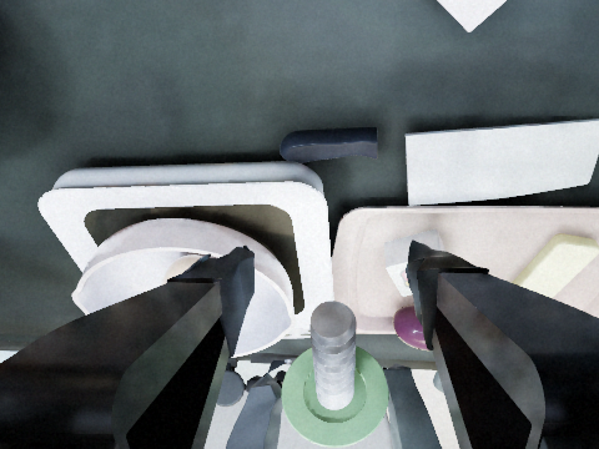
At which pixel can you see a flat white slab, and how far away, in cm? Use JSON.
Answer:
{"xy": [474, 165], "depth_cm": 27.8}

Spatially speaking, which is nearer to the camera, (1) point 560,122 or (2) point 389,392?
(2) point 389,392

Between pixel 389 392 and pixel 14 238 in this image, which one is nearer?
pixel 389 392

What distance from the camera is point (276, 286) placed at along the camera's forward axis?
266mm

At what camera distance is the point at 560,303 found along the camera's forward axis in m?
0.092

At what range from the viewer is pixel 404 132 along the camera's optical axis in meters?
0.272

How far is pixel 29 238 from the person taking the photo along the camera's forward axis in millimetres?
353

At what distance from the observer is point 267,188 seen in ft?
0.847

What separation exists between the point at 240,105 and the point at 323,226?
0.078 m

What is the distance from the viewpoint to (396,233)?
1.085 ft

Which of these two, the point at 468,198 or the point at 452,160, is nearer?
the point at 452,160

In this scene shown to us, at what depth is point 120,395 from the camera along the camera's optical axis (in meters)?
0.075

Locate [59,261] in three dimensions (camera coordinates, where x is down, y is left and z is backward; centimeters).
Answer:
(2.6, 17.0, -37.1)

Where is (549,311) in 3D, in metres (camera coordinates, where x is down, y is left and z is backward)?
(0.016, -0.045, -0.089)

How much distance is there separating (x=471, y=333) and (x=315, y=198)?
0.563 ft

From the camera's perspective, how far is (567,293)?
0.376m

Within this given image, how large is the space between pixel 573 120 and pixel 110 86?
241mm

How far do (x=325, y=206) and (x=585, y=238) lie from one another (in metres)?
0.186
